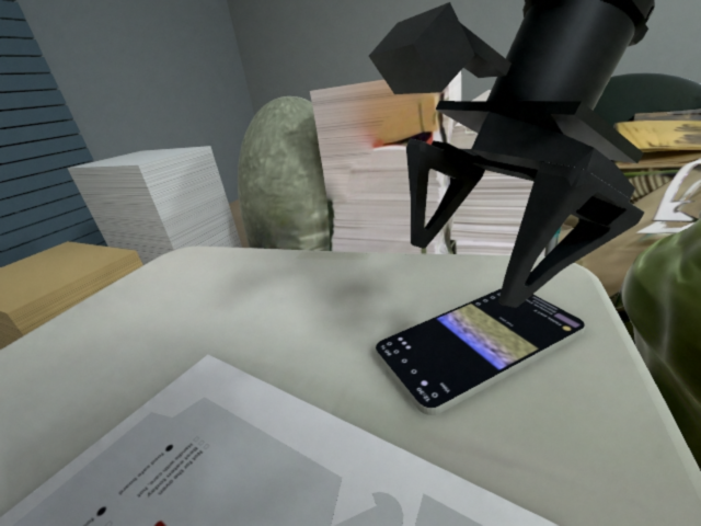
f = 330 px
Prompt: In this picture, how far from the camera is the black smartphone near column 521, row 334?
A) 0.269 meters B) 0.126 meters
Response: A

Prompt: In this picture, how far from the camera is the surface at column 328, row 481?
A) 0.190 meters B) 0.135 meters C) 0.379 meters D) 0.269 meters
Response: A

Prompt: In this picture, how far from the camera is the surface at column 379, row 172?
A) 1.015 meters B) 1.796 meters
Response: A

